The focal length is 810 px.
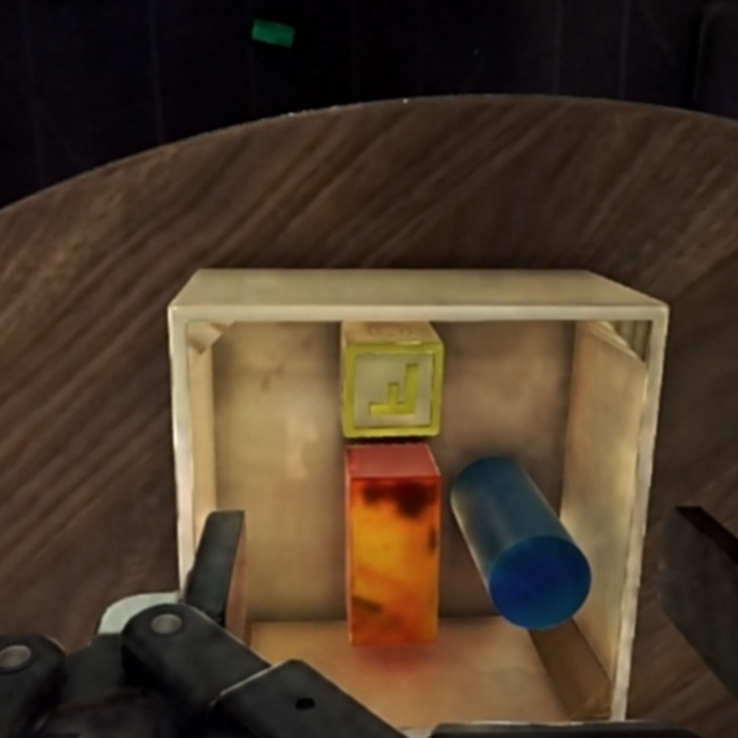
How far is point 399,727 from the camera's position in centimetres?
24.2

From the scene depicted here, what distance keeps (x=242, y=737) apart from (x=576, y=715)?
19.0 centimetres

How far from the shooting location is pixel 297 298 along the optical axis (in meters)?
0.212

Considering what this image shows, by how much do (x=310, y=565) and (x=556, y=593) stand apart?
0.093 m

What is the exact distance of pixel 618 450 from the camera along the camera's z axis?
0.238 meters

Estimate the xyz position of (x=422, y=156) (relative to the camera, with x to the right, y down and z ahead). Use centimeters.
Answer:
(1.7, -6.9, 25.8)

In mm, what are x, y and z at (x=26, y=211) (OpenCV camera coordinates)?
(-109, -50, 252)

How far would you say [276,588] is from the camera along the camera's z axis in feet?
0.949

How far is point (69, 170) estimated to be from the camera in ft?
3.975

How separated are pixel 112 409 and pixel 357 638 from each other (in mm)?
111

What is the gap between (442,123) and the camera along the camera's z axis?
0.256 metres

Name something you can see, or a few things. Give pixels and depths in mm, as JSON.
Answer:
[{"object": "orange block", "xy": [407, 537], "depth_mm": 256}, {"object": "wooden letter block", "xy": [397, 388], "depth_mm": 240}, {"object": "blue cylinder block", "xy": [550, 573], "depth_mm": 229}]

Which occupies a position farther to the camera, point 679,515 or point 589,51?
point 589,51

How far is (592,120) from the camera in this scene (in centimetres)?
26.0

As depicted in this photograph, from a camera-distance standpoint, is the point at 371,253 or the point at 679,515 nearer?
the point at 679,515

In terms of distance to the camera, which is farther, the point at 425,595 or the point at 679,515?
the point at 425,595

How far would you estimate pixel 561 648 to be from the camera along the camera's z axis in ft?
0.892

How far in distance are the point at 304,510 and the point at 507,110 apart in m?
0.151
